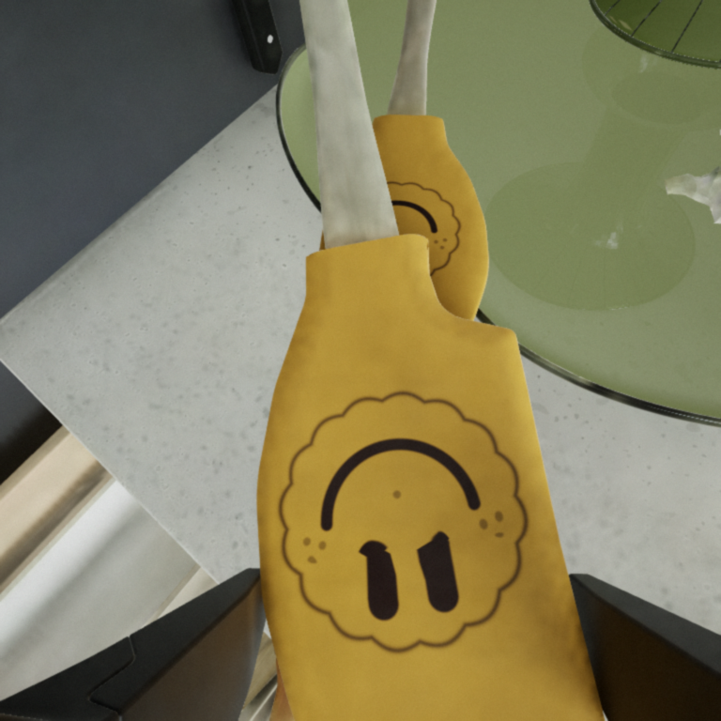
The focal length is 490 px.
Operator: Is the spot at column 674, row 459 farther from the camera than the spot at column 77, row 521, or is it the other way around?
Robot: spot at column 77, row 521
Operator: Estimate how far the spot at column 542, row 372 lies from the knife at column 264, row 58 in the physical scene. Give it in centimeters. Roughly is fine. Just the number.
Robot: 27
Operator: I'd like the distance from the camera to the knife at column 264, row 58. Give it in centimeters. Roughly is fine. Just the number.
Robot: 33
